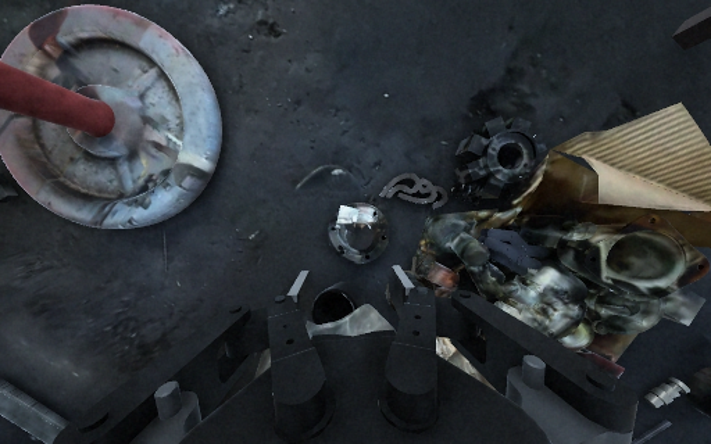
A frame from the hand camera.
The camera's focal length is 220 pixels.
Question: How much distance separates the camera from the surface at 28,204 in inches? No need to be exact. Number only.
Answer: 10

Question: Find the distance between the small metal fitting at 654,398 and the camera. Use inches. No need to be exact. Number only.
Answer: 10

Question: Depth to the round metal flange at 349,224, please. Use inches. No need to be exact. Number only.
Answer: 8

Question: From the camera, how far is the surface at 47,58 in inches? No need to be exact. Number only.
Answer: 9

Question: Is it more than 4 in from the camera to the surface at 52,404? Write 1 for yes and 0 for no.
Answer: 1

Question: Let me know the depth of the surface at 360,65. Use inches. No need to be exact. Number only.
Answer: 9

